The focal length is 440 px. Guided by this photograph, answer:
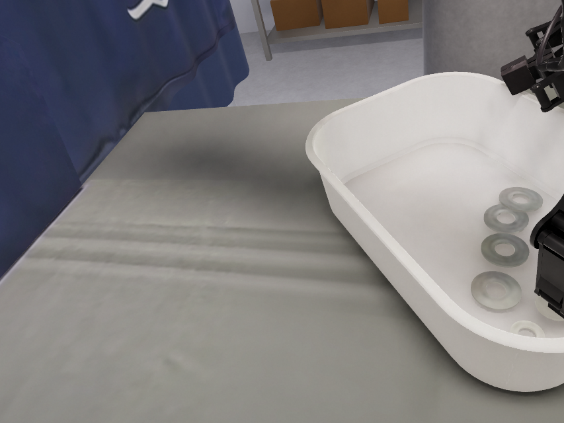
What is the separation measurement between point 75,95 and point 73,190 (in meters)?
0.100

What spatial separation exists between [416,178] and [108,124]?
1.171 feet

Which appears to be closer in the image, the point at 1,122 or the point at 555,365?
the point at 555,365

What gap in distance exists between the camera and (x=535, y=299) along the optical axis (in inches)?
10.23

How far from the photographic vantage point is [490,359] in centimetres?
20.7

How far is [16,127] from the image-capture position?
0.413 meters

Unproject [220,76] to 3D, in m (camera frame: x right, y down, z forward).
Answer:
(-0.106, -0.234, 0.771)

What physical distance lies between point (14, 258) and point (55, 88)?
0.170 meters

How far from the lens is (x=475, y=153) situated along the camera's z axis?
370 mm

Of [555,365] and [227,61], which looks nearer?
[555,365]

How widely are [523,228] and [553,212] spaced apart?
105mm

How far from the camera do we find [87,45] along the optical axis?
48.9cm

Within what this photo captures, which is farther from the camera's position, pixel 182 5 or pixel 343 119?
pixel 182 5

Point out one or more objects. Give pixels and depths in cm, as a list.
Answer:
- large washer (523, 254): 28.0 cm
- small washer (539, 304): 25.2 cm

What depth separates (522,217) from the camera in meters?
0.303

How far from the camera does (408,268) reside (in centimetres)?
22.1

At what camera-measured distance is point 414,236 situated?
318 millimetres

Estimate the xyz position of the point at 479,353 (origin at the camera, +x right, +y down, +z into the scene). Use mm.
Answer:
(96, 69, 210)
